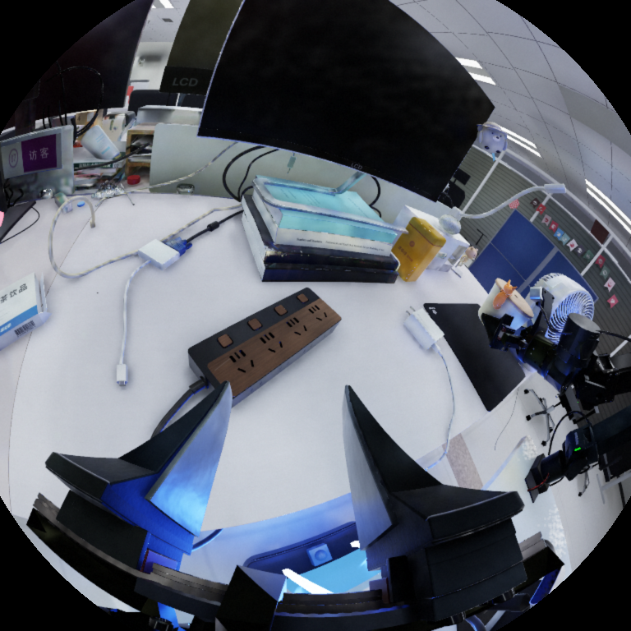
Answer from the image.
In this photo, of the dark book located at (375, 276) and the black monitor located at (366, 91), the one closer to the camera is the black monitor.
The power strip located at (248, 366) sits 0.238 metres from the camera.
The camera sees the white book located at (296, 235) at a depth of 0.372 metres.
The Euclidean distance from the black monitor located at (366, 91) to the power strip located at (248, 366) measures 0.410 metres.
